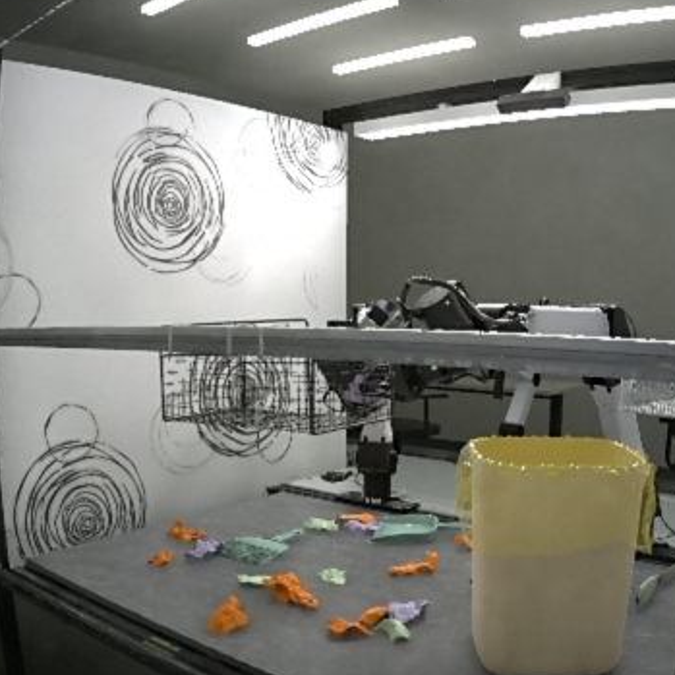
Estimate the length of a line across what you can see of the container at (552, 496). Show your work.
Physical span ≈ 24.4 cm
Edges: (456, 496), (655, 496)
Span in pixels = 655 - 456 = 199 px
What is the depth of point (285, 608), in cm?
112.3
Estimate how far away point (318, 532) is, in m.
1.517
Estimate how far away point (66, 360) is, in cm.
140.3
